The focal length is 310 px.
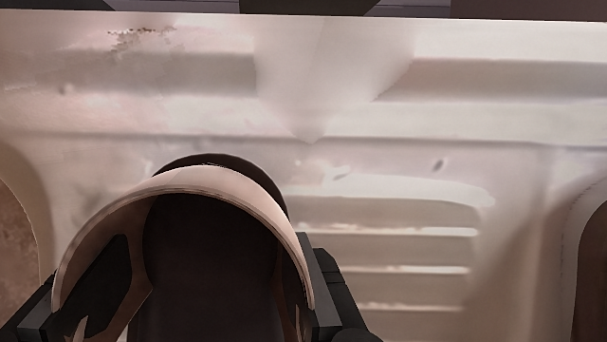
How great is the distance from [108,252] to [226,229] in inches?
1.82

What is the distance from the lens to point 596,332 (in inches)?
7.31

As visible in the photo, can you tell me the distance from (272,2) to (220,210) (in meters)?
0.261

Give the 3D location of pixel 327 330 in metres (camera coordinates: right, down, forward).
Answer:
(0.003, 0.034, 0.073)

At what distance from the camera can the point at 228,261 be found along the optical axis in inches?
4.91

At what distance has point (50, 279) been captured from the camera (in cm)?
7.6

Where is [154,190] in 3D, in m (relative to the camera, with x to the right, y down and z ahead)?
(-0.033, 0.004, 0.062)

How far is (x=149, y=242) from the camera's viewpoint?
116 millimetres

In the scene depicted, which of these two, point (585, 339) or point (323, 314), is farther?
point (585, 339)

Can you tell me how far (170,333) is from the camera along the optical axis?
122mm

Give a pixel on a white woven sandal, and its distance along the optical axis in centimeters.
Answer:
(178, 298), 12.2 centimeters

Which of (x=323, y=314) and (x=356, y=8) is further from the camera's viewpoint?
(x=356, y=8)

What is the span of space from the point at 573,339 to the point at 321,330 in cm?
18.3

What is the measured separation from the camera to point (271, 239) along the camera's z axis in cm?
12.6

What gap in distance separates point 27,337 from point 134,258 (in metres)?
0.050

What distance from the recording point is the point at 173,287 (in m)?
0.121

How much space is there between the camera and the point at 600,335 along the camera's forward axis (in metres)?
0.185

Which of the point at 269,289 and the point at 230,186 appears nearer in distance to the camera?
the point at 230,186
